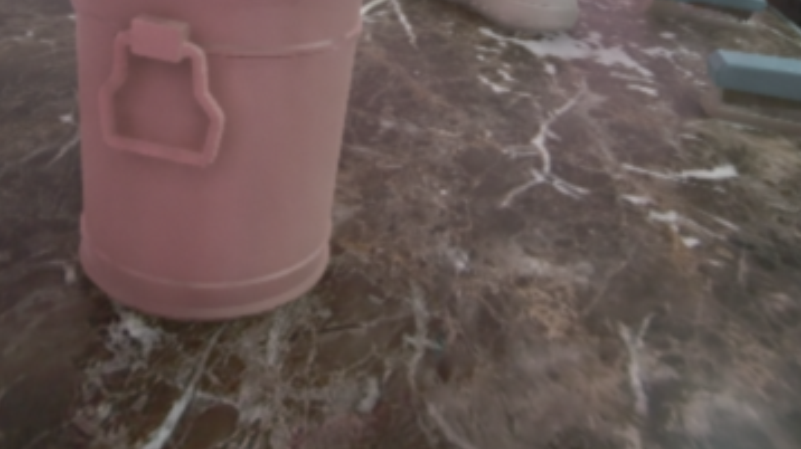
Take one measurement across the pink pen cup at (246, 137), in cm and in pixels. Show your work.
Physical size ≈ 8.2 cm
Edge pixels: (80, 119), (339, 148)
Size in pixels = √((339 - 80)² + (148 - 119)²) = 261 px
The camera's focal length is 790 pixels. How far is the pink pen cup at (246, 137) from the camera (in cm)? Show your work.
Distance = focal length · physical size / size in pixels = 790 · 8.2 / 261 = 24.8 cm
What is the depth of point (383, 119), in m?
0.436
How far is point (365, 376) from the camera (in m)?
0.249
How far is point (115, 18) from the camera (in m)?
0.222
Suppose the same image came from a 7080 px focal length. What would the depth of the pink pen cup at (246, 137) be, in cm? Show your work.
Distance = focal length · physical size / size in pixels = 7080 · 8.2 / 261 = 222.4 cm
